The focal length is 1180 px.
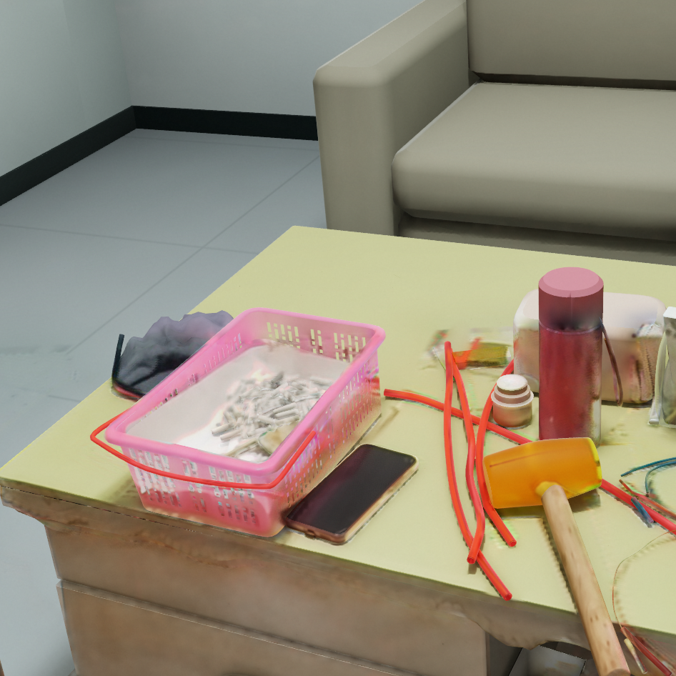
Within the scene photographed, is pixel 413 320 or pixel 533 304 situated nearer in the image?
pixel 533 304

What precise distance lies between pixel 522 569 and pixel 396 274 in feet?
2.40

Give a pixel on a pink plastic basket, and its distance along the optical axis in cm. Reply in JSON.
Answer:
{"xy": [179, 443], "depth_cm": 138.7}

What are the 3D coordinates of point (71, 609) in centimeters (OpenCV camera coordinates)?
(-34.2, 34.8, 152.3)

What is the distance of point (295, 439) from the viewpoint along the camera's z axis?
1.25m

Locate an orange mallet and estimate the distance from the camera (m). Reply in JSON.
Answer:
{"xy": [549, 483], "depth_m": 1.249}

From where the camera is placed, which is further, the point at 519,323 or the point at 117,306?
the point at 117,306

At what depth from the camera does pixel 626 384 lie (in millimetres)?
1430

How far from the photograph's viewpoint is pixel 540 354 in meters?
1.33

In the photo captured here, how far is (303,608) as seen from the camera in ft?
4.43

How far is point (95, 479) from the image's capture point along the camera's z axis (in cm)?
140.6

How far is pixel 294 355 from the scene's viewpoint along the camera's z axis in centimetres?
151.2

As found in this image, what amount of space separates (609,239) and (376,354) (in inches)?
44.18

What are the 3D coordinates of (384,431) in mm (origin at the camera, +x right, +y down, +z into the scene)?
(57, 115, 1444)

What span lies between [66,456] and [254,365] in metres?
0.26

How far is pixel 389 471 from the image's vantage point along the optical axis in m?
1.34

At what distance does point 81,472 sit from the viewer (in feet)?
4.67

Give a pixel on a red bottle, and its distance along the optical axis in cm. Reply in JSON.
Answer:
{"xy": [581, 381], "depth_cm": 131.8}

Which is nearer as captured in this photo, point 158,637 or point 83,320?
point 158,637

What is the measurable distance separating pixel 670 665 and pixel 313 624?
0.42 metres

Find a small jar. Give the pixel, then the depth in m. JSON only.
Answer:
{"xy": [522, 406], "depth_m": 1.410}
